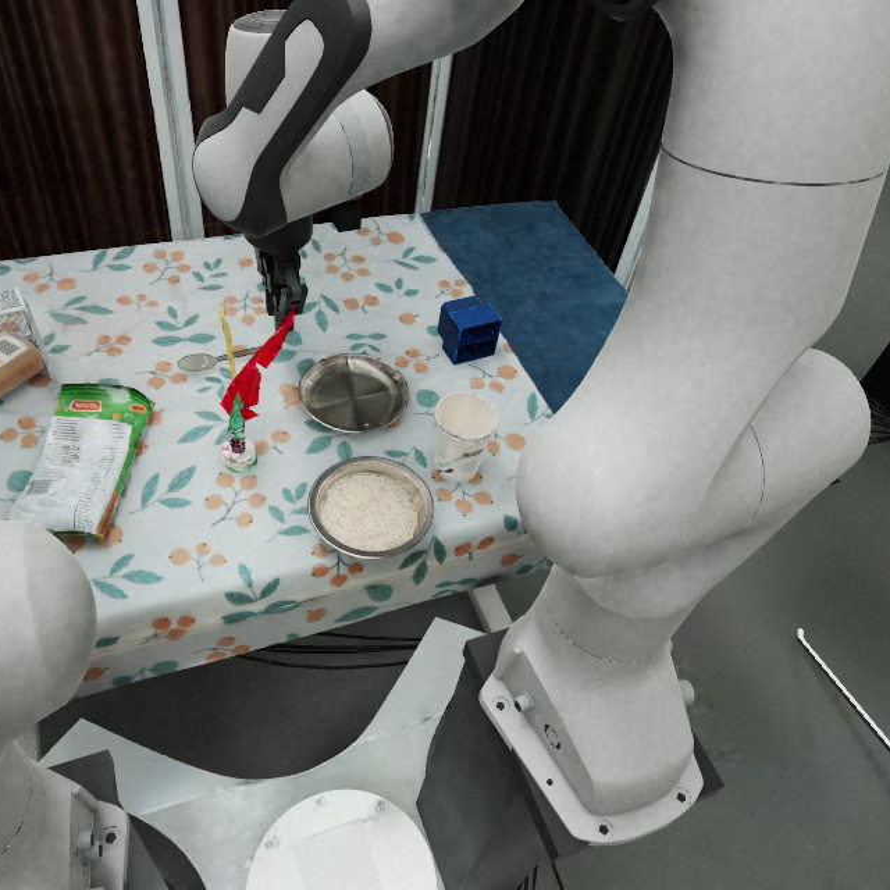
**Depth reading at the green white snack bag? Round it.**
about 34 inches

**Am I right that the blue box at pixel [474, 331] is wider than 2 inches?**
yes

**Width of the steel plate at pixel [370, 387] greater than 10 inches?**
no

